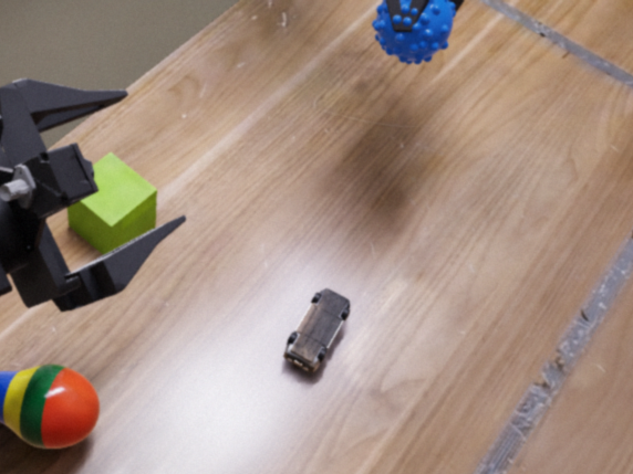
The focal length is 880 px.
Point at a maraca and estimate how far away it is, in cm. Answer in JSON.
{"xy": [42, 396], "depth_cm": 60.8}
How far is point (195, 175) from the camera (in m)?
0.801
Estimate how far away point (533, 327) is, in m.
0.748
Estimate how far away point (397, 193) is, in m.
0.813
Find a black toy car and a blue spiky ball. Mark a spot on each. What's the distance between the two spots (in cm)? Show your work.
Black toy car: pixel (319, 320), depth ≈ 70.3 cm
Blue spiky ball: pixel (418, 43), depth ≈ 65.2 cm
Difference in the image plane ≈ 22.0 cm
Depth difference = 70.3 - 65.2 = 5.1 cm
Distance = √(difference in the image plane² + depth difference²) = √(22.0² + 5.1²) = 22.6 cm
